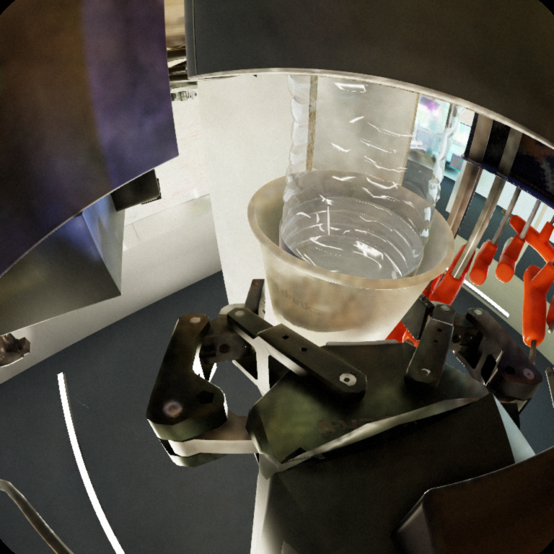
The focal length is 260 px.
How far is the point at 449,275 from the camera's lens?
18.2 cm

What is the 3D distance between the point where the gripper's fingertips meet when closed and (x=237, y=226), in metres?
0.39

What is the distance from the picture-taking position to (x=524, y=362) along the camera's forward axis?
0.07 metres

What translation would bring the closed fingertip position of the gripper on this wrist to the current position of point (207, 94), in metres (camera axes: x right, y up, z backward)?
(-0.160, 0.333, -0.215)

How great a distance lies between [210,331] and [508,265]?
0.24 m

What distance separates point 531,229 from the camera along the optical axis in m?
0.15

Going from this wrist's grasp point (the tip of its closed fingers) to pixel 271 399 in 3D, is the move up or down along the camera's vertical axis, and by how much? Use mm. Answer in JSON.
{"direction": "down", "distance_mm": 31}

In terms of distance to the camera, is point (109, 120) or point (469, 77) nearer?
point (469, 77)

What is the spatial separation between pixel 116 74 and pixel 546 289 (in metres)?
0.26

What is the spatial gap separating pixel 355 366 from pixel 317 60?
84 millimetres

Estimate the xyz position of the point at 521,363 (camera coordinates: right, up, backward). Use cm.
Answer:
(9.6, -3.4, -6.7)

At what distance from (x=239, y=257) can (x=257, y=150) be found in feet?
0.89

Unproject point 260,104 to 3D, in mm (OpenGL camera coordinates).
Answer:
(-22, 233, -302)

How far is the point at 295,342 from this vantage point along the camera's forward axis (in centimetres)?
8.6

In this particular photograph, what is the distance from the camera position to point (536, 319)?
4.16 inches

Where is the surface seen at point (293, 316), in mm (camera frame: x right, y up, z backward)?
(7, -16, -108)

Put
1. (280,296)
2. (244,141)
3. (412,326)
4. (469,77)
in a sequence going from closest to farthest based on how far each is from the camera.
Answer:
(469,77)
(280,296)
(412,326)
(244,141)

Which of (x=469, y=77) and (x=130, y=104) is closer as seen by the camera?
(x=469, y=77)

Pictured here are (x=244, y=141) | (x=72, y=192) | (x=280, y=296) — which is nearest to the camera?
(x=72, y=192)

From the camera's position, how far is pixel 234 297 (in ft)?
2.45

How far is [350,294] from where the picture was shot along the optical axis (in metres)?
0.08

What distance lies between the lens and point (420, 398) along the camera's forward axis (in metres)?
0.07

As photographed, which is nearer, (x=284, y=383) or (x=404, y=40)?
(x=404, y=40)

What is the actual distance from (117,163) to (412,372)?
0.12 m

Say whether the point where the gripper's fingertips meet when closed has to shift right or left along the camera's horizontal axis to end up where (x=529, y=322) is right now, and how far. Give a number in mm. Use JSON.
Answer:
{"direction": "right", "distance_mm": 125}

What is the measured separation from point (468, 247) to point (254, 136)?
1.033 feet

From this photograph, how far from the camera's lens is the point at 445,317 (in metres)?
0.10
